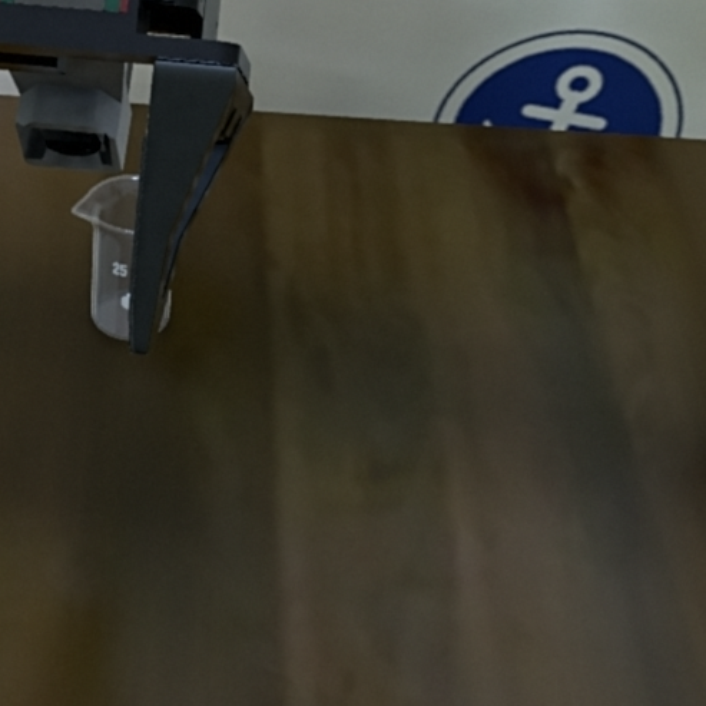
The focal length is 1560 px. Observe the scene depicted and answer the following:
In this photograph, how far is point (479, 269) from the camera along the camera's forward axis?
0.703 m

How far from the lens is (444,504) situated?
0.591 meters

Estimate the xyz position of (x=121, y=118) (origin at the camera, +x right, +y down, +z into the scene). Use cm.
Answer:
(-7.3, -7.4, 49.0)

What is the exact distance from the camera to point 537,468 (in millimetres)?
612

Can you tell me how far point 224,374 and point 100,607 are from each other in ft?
0.428

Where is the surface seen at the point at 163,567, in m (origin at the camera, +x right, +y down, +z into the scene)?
(-0.067, 0.076, 0.548)

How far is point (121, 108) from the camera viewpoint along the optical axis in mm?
488

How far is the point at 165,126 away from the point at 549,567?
263 millimetres

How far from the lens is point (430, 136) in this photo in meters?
0.779

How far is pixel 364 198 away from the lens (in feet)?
2.403

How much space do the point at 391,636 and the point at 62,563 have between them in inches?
4.65

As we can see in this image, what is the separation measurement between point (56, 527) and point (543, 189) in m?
0.315

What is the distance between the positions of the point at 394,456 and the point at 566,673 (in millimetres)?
112

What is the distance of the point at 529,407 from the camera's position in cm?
63.8

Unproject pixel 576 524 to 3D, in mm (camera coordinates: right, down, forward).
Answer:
(83, 64, 592)

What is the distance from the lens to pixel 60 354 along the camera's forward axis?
0.624 metres

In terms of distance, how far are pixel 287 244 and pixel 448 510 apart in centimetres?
16.7

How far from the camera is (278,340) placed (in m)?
0.649
